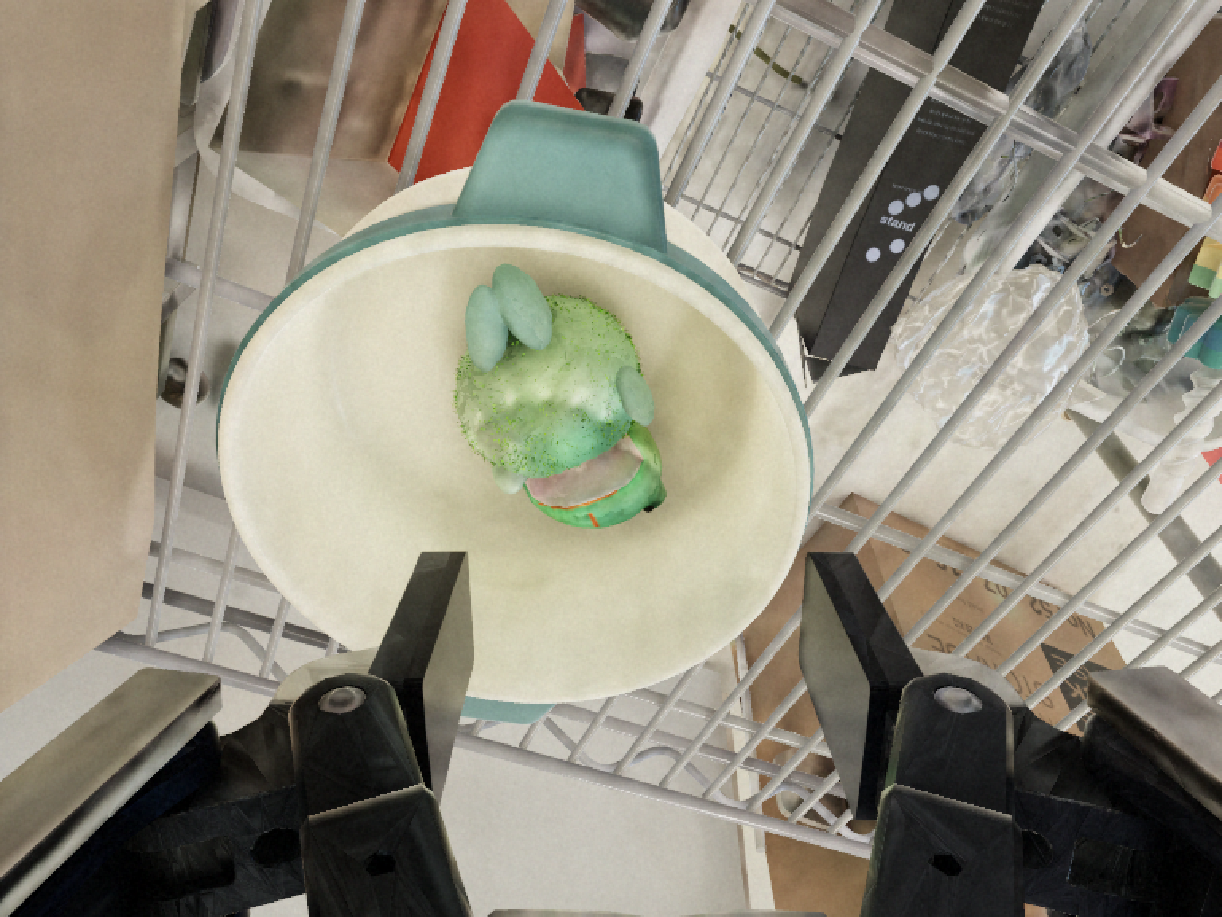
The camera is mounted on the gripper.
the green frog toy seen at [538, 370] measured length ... 7 cm.
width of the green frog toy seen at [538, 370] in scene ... 5 cm.
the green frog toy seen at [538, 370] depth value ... 20 cm.
